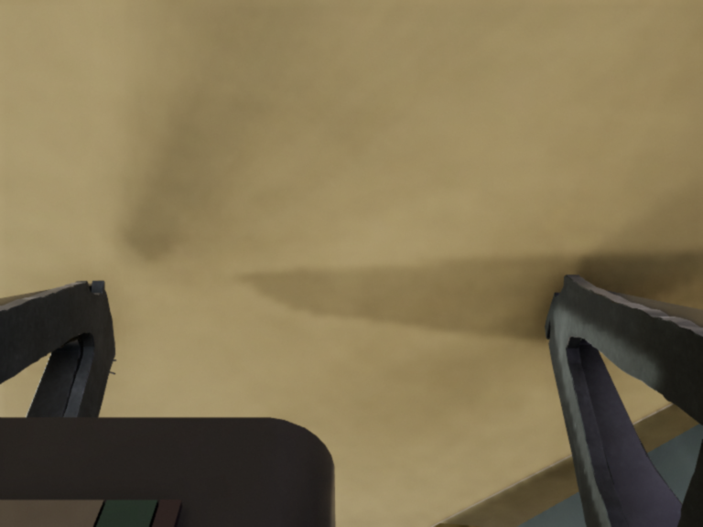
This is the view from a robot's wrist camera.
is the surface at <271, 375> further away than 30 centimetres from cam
no
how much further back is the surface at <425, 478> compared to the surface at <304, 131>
8.2 centimetres
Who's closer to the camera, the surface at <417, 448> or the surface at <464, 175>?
the surface at <464, 175>
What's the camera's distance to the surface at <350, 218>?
12.9 centimetres
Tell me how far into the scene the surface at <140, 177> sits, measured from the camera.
12.7 centimetres
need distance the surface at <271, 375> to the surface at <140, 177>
6.2 centimetres
